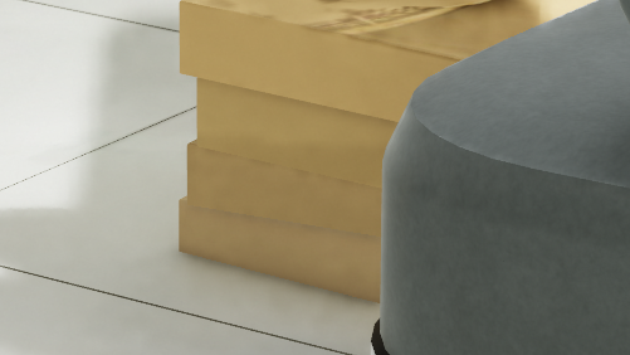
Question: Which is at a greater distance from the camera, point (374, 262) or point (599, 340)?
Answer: point (374, 262)

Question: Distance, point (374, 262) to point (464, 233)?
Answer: 0.46 meters

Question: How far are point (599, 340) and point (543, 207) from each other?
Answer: 0.08 meters

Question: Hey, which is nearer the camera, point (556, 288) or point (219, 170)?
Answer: point (556, 288)

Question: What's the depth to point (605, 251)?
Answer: 1.74 meters

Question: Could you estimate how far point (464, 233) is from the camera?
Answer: 1.79 meters

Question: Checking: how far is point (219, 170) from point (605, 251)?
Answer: 0.60 meters

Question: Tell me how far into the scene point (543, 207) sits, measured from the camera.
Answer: 1.76 meters

